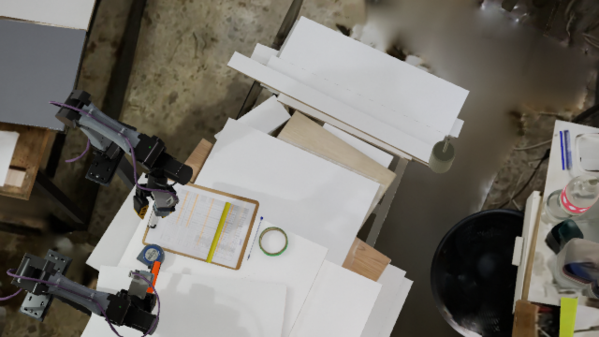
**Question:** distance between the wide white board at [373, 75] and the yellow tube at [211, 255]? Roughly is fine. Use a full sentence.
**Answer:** The direct distance between the wide white board at [373, 75] and the yellow tube at [211, 255] works out to 0.9 m.

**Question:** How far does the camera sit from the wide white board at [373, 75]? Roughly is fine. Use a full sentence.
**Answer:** The wide white board at [373, 75] appears at a camera distance of 3.4 m.

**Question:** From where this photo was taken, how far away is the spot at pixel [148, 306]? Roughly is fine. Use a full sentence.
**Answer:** In camera coordinates, the spot at pixel [148, 306] has a depth of 2.7 m.

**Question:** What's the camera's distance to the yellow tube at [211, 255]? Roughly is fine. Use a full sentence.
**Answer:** In camera coordinates, the yellow tube at [211, 255] has a depth of 2.9 m.

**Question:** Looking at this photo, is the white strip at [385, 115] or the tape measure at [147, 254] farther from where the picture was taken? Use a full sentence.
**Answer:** Measured from the camera, the farther of the white strip at [385, 115] and the tape measure at [147, 254] is the white strip.

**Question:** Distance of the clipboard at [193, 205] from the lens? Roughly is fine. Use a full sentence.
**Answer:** In camera coordinates, the clipboard at [193, 205] has a depth of 3.0 m.

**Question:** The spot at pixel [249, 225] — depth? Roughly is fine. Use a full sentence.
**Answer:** From where the picture was taken, the spot at pixel [249, 225] is about 2.9 m away.

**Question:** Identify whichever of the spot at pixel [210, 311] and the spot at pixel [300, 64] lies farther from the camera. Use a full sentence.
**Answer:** Between the spot at pixel [210, 311] and the spot at pixel [300, 64], the greater distance from the camera belongs to the spot at pixel [300, 64].

